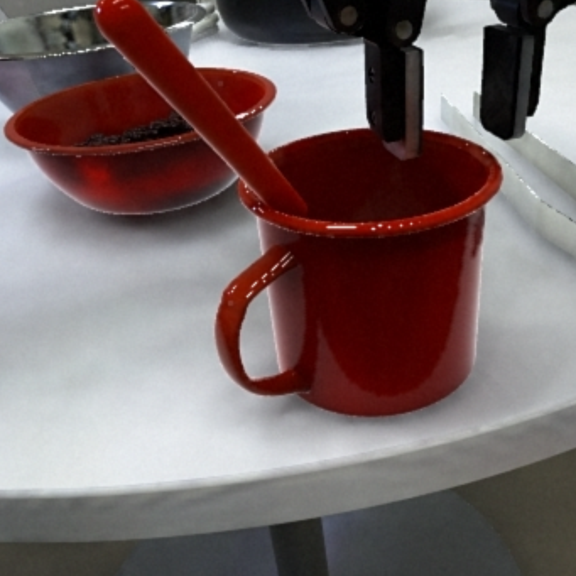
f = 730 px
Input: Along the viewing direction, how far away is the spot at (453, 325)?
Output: About 25.1 centimetres.
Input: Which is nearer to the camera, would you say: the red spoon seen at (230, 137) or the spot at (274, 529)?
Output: The red spoon seen at (230, 137).
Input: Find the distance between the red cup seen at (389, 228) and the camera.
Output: About 21.7 centimetres.
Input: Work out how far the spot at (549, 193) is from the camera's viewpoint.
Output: About 41.4 centimetres.
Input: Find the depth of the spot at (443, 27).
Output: About 80.5 centimetres.
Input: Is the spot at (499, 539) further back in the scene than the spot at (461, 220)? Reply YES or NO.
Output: YES.
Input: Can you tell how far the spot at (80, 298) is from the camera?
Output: About 36.6 centimetres.
